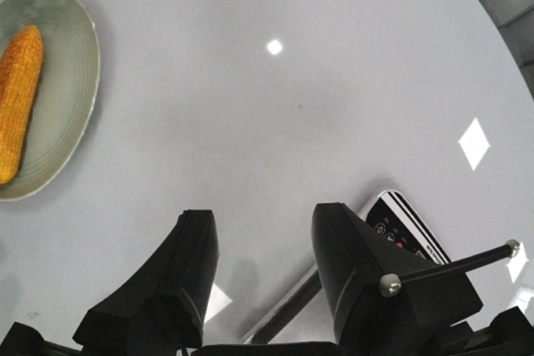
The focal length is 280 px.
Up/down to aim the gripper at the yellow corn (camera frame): up
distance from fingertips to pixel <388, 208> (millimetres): 142
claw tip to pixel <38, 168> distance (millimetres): 199
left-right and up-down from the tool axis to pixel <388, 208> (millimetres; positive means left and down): [-106, +45]
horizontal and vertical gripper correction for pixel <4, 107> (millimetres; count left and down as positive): [+195, -59]
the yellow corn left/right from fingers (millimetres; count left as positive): +196
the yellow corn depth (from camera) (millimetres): 144
